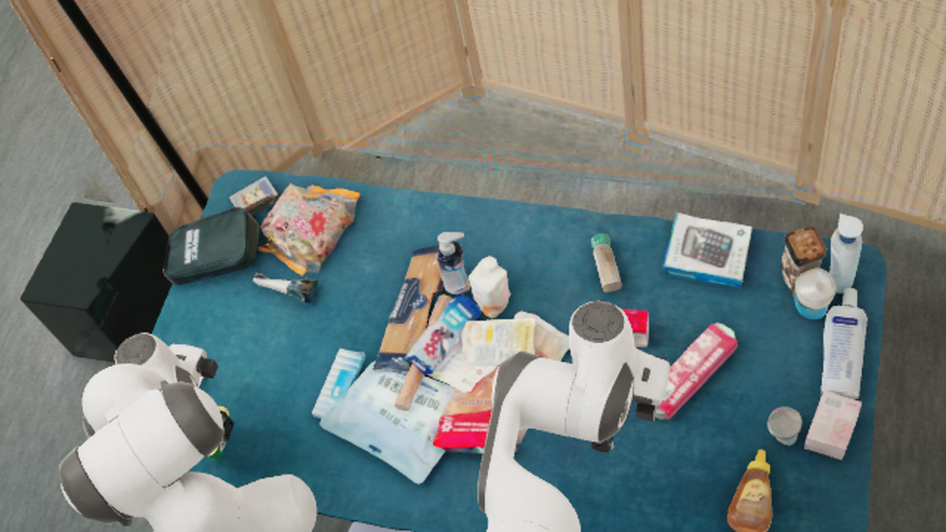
Please compute the straight-line distance between the honey bottle located at column 754, row 506 and the dark case located at column 201, row 240. Report lengths in feet. Just about 3.9 ft.
Measure the width of the dark case located at column 201, row 240 from the image. Report lengths in feet. Maybe 0.4 ft.
Depth reading at the dark case located at column 201, row 240? Report lengths in feet. Roughly 8.3 ft.
Give an estimate of the overall length of the dark case located at column 201, row 240. Report lengths in feet. around 0.6 ft
